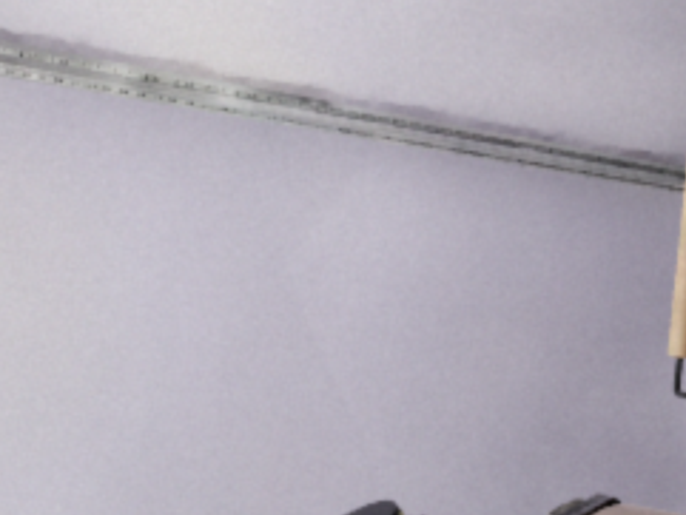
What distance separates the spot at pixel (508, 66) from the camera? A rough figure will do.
about 32 in
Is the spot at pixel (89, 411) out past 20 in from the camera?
yes
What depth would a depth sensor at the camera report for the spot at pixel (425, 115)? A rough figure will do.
about 37 in
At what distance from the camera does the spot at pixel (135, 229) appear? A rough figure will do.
about 37 in
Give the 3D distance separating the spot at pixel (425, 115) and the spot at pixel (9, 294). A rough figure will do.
about 20 in
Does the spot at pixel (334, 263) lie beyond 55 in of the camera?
no
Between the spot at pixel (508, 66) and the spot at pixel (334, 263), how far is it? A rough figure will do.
about 12 in
